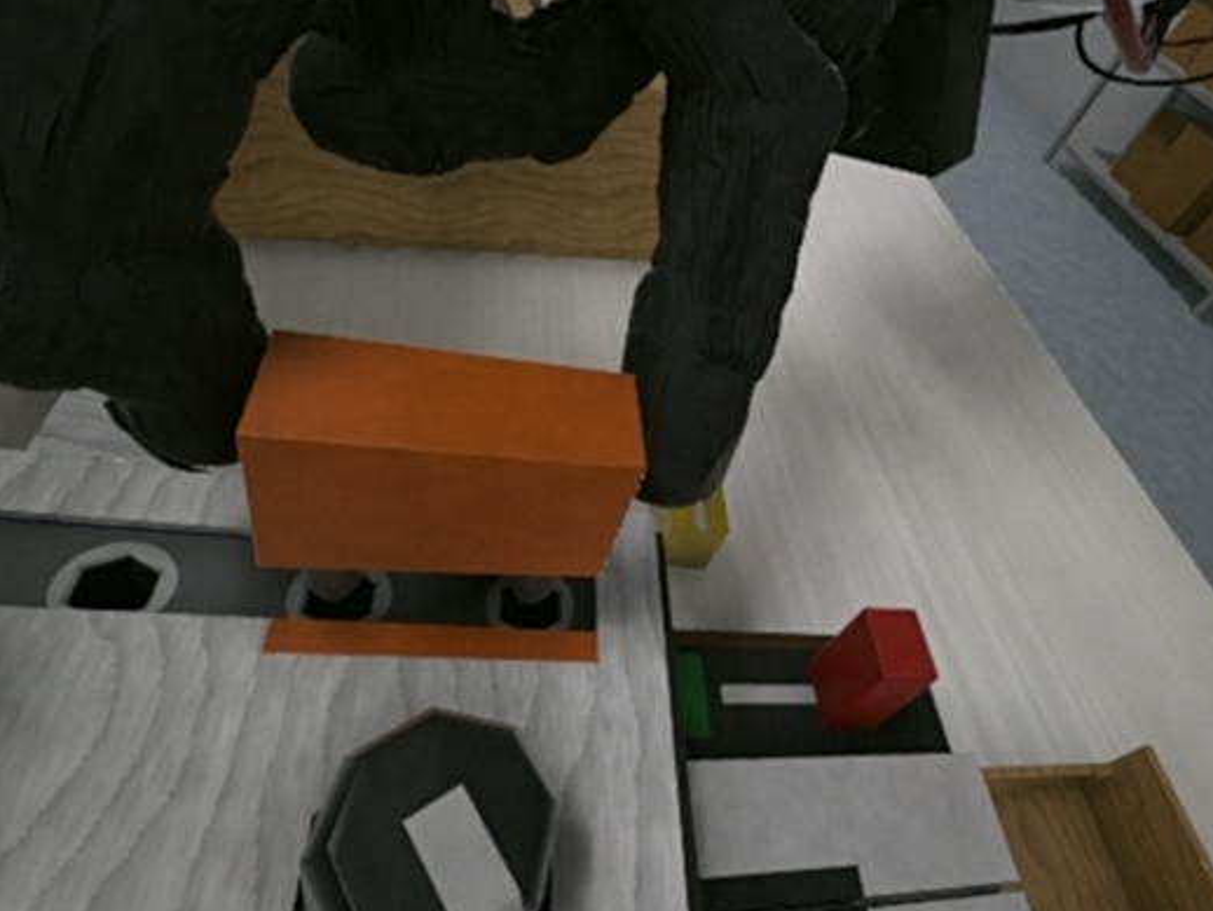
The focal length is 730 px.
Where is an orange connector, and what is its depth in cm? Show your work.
Position in the image: (321, 469)
Opposite edges: (239, 456), (629, 504)
Apparent size = sqrt((629 - 239)^2 + (504 - 456)^2) = 393 px
Real size: about 4.2 cm
Depth = focal length * real size / apparent size = 730 * 4.2 / 393 = 7.8 cm
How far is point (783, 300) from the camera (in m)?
0.103
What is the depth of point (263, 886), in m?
0.082
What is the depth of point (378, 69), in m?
0.091
